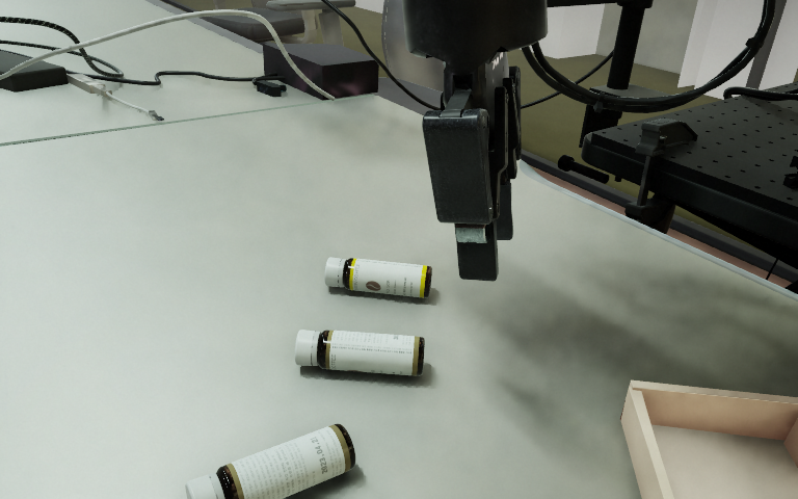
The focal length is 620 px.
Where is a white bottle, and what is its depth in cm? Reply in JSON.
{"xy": [361, 274], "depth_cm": 45.5}
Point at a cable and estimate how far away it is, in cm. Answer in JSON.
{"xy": [87, 44], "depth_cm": 73.8}
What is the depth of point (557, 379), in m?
0.390
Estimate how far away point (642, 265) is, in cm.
52.4
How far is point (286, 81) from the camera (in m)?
0.990
